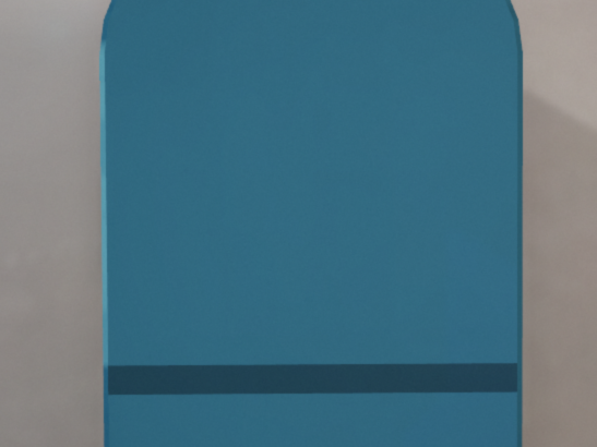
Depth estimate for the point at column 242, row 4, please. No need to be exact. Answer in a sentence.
The point at column 242, row 4 sits 3 inches from the camera.
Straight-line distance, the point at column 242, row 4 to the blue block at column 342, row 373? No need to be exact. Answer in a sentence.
The distance separating the point at column 242, row 4 and the blue block at column 342, row 373 is roughly 1 inch.
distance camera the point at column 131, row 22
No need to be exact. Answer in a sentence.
From the look of it, the point at column 131, row 22 is 3 inches from the camera.
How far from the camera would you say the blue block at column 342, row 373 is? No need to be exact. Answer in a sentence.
The depth of the blue block at column 342, row 373 is 3 inches.
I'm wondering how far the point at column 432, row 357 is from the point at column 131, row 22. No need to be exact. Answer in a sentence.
As the crow flies, the point at column 131, row 22 to the point at column 432, row 357 is 1 inch.
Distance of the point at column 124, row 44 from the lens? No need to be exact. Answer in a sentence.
The point at column 124, row 44 sits 3 inches from the camera.
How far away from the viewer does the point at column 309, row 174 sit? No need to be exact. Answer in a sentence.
The distance from the camera to the point at column 309, row 174 is 3 inches.
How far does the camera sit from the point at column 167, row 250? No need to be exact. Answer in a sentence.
Looking through the camera, the point at column 167, row 250 is about 3 inches away.
